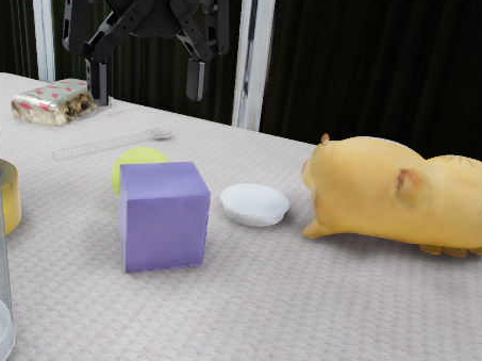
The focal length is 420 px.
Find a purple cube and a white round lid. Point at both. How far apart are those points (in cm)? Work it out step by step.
Purple cube: at (151, 233), depth ≈ 33.9 cm
White round lid: at (261, 198), depth ≈ 46.7 cm
Difference across the image ≈ 10.2 cm
Depth difference = 46.7 - 33.9 = 12.8 cm
Straight-line distance = √(difference across the image² + depth difference²) = √(10.2² + 12.8²) = 16.4 cm
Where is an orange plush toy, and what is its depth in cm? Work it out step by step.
Location: (387, 187)
Opposite edges: (393, 239), (405, 145)
Size in the image = √((405 - 393)² + (239 - 145)²) = 95 px
True size ≈ 9.2 cm
Depth = focal length · true size / size in the image = 420 · 9.2 / 95 = 40.7 cm
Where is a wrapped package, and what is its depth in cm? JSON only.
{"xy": [35, 105], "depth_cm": 63.7}
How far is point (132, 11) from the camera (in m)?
0.338
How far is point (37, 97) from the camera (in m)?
0.645
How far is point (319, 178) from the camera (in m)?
0.415
